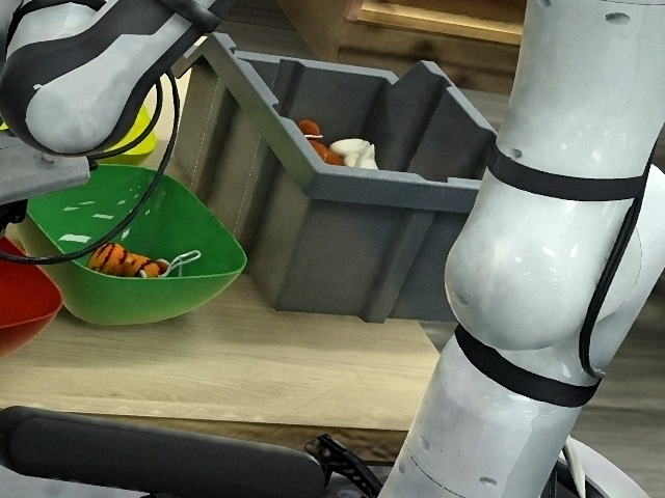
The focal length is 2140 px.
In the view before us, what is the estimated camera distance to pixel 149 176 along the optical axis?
6.809ft

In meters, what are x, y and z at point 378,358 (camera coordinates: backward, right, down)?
(-2.076, 0.045, 0.106)

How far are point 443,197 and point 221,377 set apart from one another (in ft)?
0.94

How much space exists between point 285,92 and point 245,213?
0.27m

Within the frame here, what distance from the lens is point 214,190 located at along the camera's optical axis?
7.268 ft

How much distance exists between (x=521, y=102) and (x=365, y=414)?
1.877ft

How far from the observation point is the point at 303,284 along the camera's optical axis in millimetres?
2078

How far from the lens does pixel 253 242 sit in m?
2.13

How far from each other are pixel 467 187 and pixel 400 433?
25.5 centimetres

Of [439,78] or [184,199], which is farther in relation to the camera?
[439,78]

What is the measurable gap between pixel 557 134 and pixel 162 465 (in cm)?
50.0

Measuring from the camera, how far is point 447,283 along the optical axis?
146.4 centimetres

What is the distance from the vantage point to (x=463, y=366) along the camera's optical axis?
5.124 ft

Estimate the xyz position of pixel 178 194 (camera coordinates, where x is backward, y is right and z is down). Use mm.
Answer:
(-2068, -149, -53)

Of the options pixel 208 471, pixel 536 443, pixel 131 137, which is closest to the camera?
pixel 208 471

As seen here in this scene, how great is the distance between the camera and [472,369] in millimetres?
1557

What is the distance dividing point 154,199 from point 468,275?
0.69 meters

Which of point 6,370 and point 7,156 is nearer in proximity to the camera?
point 7,156

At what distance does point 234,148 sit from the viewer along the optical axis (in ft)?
7.13

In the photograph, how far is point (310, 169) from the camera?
199.1 cm

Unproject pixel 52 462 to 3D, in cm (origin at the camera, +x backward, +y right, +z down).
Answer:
(-102.2, -13.4, 10.2)

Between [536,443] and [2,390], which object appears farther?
[2,390]

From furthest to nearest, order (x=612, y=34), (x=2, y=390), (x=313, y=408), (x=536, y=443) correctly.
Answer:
(x=313, y=408) → (x=2, y=390) → (x=536, y=443) → (x=612, y=34)
